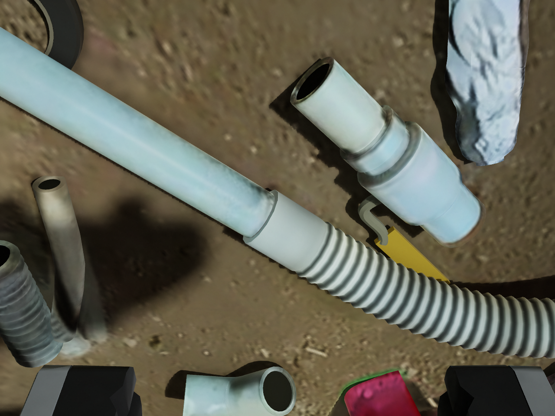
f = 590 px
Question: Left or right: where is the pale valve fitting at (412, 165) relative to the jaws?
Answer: right

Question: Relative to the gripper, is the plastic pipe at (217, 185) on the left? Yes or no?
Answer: yes

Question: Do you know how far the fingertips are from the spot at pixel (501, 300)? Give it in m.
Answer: 0.283 meters

